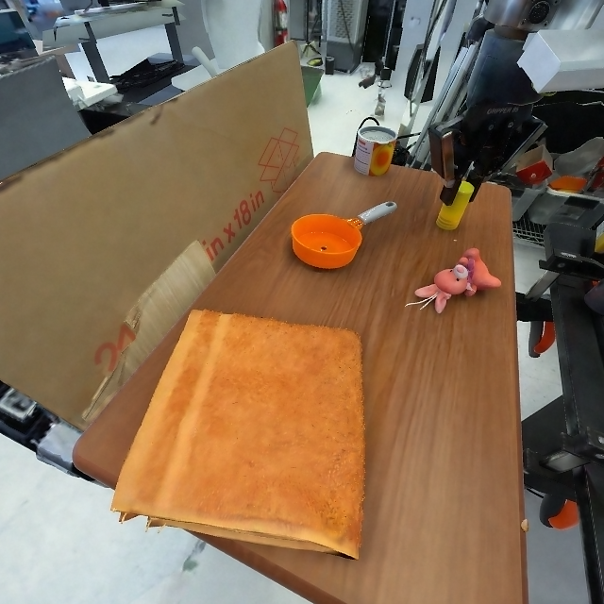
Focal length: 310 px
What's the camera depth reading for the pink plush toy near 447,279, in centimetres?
Depth: 34.5 centimeters.
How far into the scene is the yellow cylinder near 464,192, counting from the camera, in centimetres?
Looks like 39.6 centimeters.
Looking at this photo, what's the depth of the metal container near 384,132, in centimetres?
Approximately 53.7 centimeters.
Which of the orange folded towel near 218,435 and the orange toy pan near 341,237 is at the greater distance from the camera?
The farther one is the orange toy pan.
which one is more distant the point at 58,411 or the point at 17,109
The point at 17,109, by depth.
